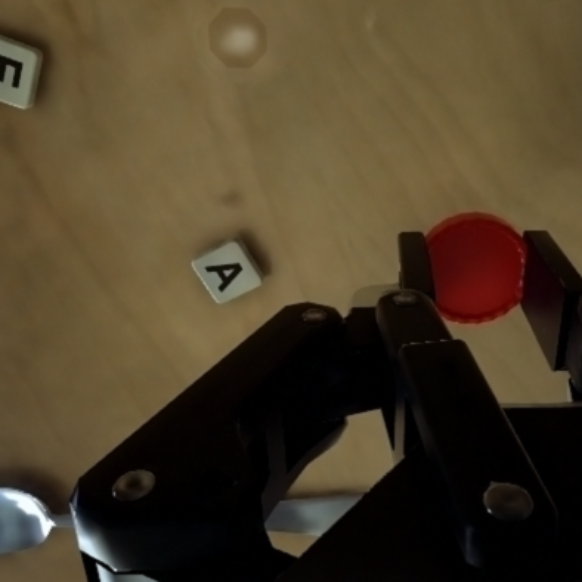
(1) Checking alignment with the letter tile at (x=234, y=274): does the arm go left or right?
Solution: left
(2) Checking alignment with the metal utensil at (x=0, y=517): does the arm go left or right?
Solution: left
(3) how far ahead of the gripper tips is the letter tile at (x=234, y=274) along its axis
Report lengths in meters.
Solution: about 0.037 m
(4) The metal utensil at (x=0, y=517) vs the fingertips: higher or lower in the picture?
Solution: lower
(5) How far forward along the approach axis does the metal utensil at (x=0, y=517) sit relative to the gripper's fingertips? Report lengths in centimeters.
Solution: about 3.3 cm
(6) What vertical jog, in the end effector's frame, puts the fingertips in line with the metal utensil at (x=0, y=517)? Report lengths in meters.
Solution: down by 0.126 m
